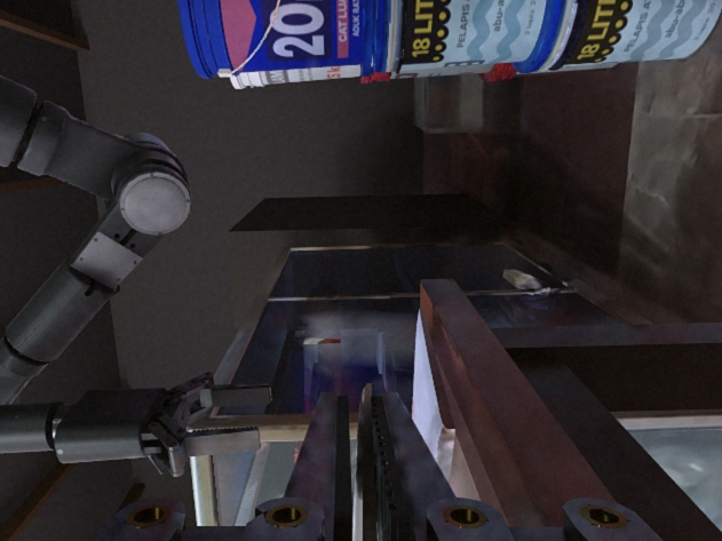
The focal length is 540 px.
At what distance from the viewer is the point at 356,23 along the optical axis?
44.97 inches

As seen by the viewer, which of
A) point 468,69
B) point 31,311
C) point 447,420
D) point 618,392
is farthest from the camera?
point 468,69

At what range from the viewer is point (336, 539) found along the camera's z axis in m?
0.09

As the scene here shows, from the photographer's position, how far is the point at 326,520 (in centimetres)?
8.3

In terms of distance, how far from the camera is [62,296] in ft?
1.78

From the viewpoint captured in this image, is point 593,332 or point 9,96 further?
point 9,96

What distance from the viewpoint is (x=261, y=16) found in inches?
43.91

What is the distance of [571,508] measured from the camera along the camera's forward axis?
0.08 meters

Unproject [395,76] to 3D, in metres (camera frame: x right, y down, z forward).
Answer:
(0.099, -0.568, 1.590)

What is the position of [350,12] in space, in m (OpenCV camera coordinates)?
(-0.022, -0.537, 1.127)

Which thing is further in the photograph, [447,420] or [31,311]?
[31,311]

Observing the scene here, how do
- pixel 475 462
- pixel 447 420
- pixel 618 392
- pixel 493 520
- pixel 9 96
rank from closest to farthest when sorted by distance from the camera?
1. pixel 493 520
2. pixel 475 462
3. pixel 447 420
4. pixel 618 392
5. pixel 9 96

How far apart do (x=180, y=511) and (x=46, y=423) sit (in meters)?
0.54

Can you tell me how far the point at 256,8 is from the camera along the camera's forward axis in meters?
1.11

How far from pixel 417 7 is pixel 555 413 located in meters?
1.02

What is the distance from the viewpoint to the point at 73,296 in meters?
0.54

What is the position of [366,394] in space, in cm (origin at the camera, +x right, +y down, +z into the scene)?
(0.1, 3.3, 14.7)

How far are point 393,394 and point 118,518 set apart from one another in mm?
83

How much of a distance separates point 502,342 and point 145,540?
1.118 feet

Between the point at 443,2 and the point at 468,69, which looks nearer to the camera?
the point at 443,2

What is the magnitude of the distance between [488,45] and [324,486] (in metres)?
1.25

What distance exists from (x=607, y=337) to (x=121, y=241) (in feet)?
1.53

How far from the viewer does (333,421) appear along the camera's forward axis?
0.13m
